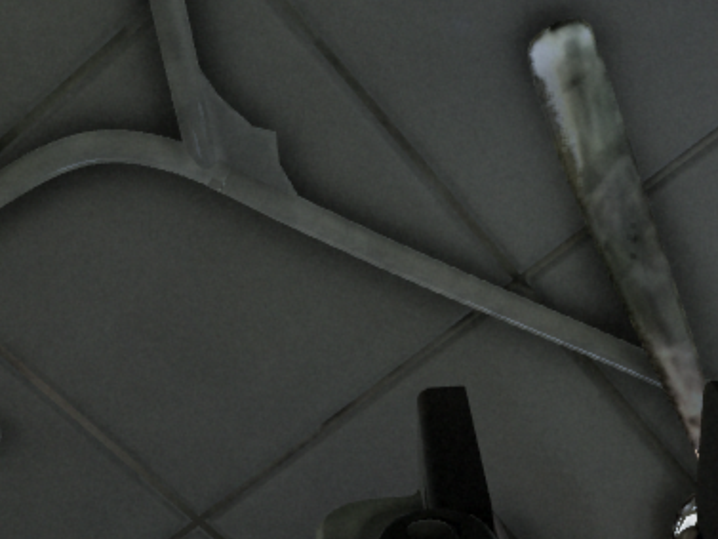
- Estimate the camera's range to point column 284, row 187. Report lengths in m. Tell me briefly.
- Around 0.293 m.
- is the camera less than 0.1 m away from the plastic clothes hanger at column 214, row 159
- No
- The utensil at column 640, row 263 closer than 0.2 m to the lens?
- No
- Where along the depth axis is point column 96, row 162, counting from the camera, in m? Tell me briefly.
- Somewhere near 0.285 m.
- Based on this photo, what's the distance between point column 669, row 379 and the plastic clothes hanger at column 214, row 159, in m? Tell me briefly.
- It's about 0.128 m.
